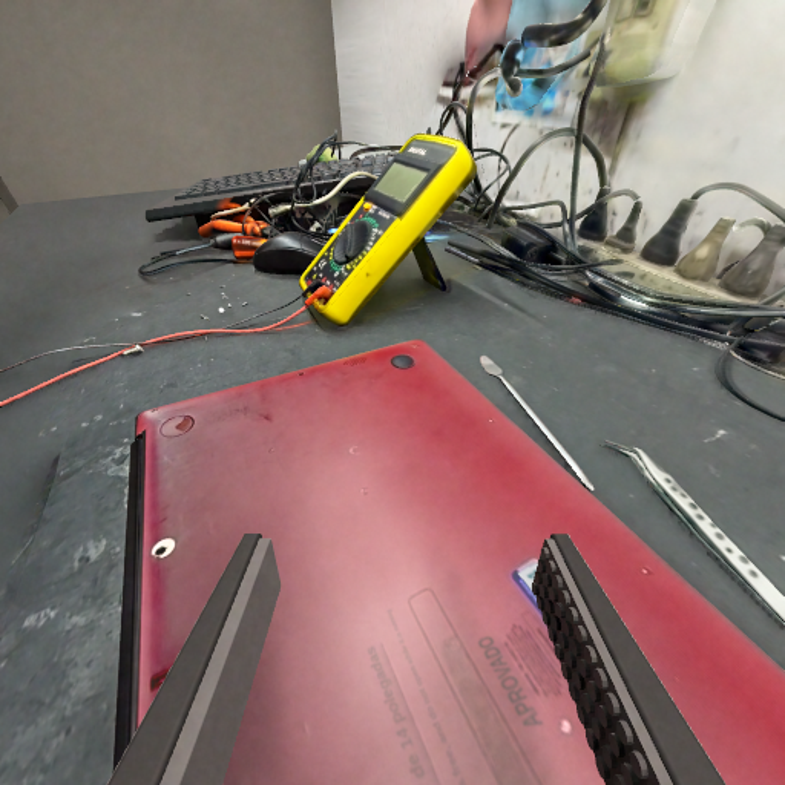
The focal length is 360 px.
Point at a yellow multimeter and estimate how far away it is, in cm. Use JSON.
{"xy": [426, 169], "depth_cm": 32.2}
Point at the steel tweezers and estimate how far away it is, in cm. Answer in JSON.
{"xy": [693, 522], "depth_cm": 19.0}
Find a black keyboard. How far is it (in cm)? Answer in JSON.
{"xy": [269, 181], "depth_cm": 55.2}
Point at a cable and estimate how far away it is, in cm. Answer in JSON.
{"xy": [704, 312], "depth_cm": 32.4}
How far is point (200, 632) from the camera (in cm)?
7.4
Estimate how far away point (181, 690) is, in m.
0.07
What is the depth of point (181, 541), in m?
0.17
